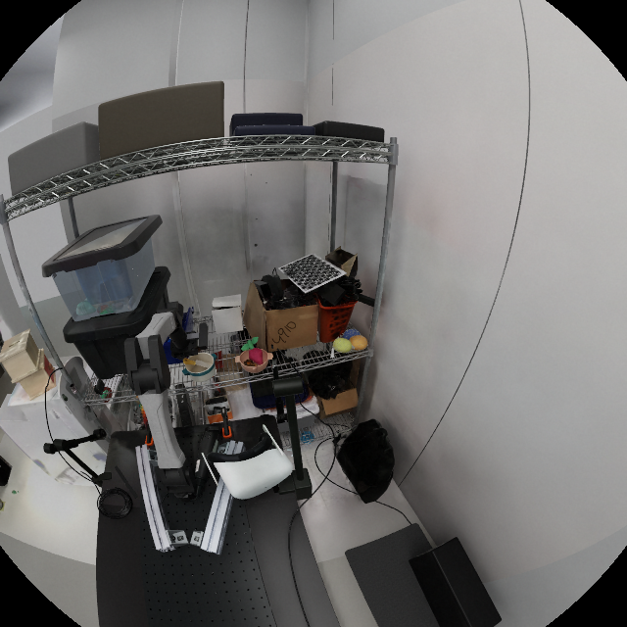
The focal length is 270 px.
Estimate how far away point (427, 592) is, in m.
0.663
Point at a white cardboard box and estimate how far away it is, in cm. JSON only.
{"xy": [230, 311], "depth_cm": 123.4}
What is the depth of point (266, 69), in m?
1.238
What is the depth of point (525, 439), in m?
0.538
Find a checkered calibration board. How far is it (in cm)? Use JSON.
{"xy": [310, 272], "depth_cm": 116.5}
